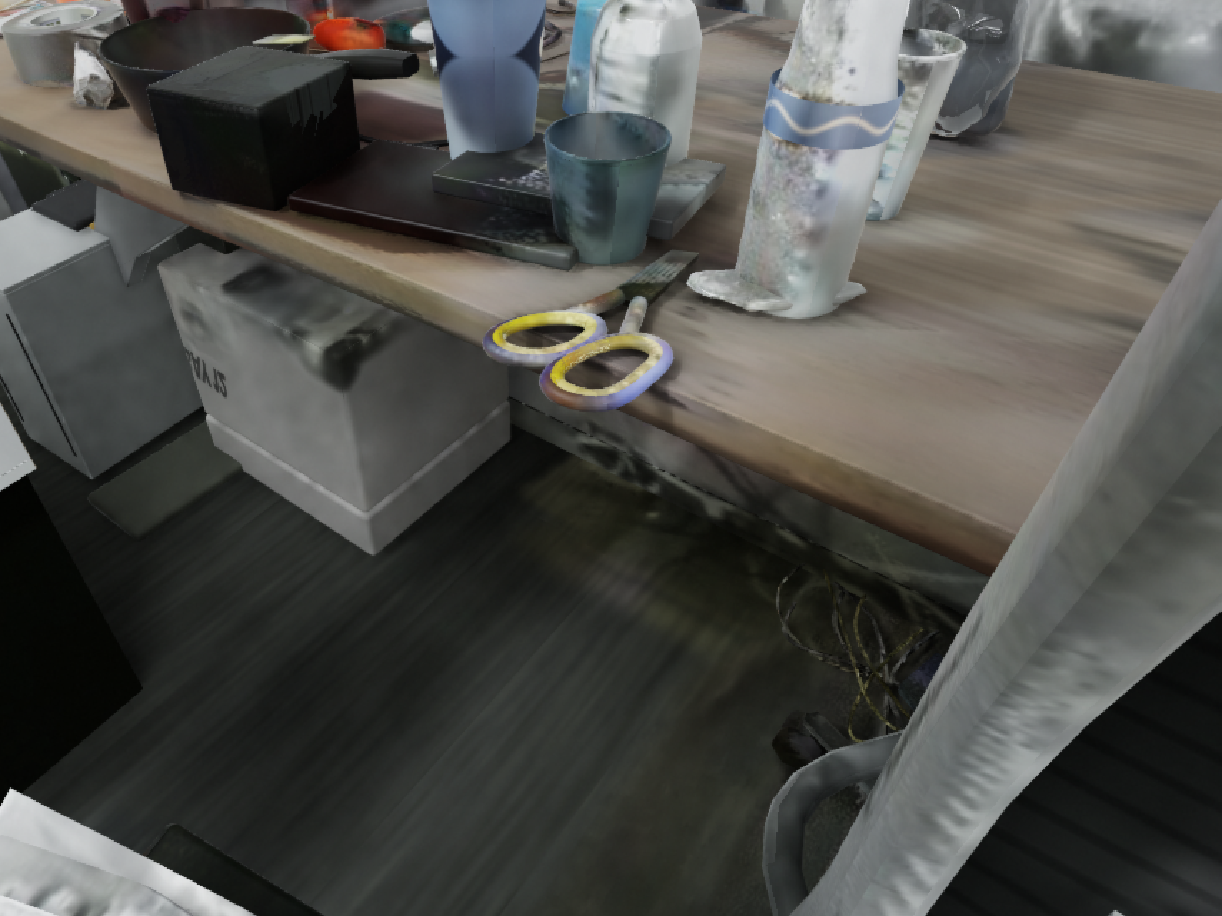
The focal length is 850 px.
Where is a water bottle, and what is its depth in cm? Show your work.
Pixel: (845, 117)
Endpoints: (769, 87), (894, 123)
Size in the image = sqrt((894 - 769)**2 + (123 - 87)**2) = 130 px
Real size ~ 6.3 cm
Distance = focal length * real size / size in the image = 850 * 6.3 / 130 = 41.2 cm
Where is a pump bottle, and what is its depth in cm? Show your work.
Pixel: (663, 20)
Endpoints: (603, 5), (698, 17)
Size in the image = sqrt((698 - 603)**2 + (17 - 5)**2) = 96 px
Real size ~ 6.0 cm
Distance = focal length * real size / size in the image = 850 * 6.0 / 96 = 53.1 cm
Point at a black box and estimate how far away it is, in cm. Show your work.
Pixel: (305, 103)
Endpoints: (163, 153), (355, 104)
Size in the image = sqrt((355 - 163)**2 + (153 - 104)**2) = 198 px
Real size ~ 14.3 cm
Distance = focal length * real size / size in the image = 850 * 14.3 / 198 = 61.4 cm
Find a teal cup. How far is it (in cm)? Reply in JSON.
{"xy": [615, 180], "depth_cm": 48.7}
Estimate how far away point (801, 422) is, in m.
0.418
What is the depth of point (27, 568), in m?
0.969
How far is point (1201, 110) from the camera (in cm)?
68.5
